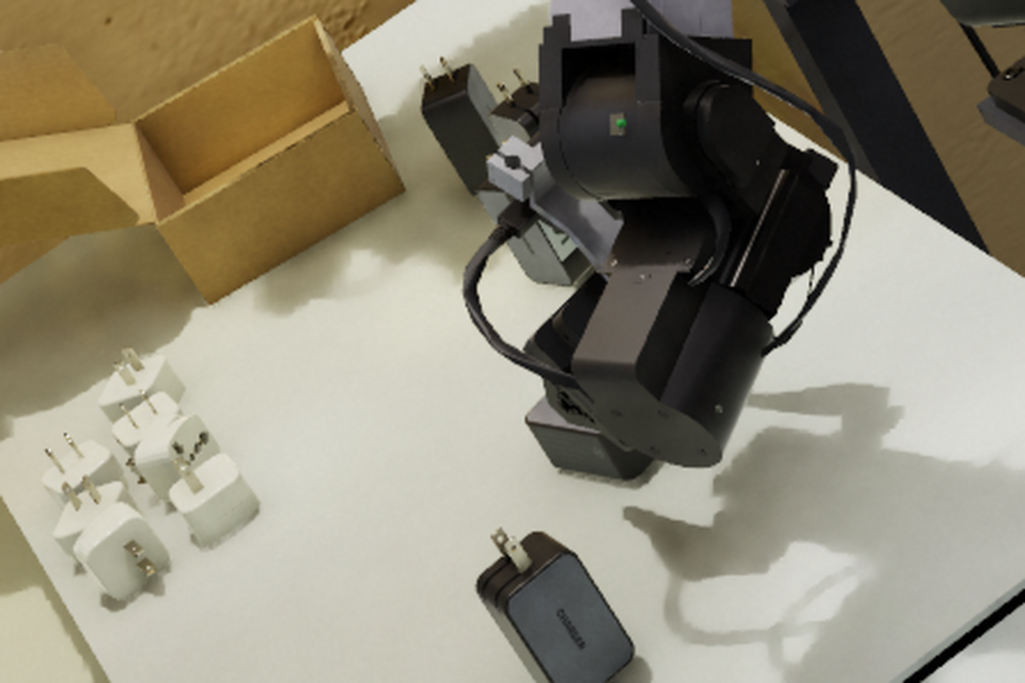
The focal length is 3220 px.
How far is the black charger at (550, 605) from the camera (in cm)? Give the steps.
Physical span: about 4.4 cm
Edges: (505, 636), (591, 579)
Apparent span = sqrt((591 - 505)^2 + (636 - 579)^2) = 103 px
Depth = focal length * physical span / apparent span = 3220 * 4.4 / 103 = 137.6 cm
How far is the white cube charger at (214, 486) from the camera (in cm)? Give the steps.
Physical span: about 3.7 cm
Edges: (178, 511), (240, 470)
Apparent span = sqrt((240 - 178)^2 + (511 - 470)^2) = 74 px
Depth = focal length * physical span / apparent span = 3220 * 3.7 / 74 = 161.0 cm
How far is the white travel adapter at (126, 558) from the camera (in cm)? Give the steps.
Physical span: about 4.2 cm
Edges: (94, 518), (146, 583)
Apparent span = sqrt((146 - 94)^2 + (583 - 518)^2) = 83 px
Depth = focal length * physical span / apparent span = 3220 * 4.2 / 83 = 162.9 cm
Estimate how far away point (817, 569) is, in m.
1.393
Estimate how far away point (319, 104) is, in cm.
203.0
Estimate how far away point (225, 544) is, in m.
1.641
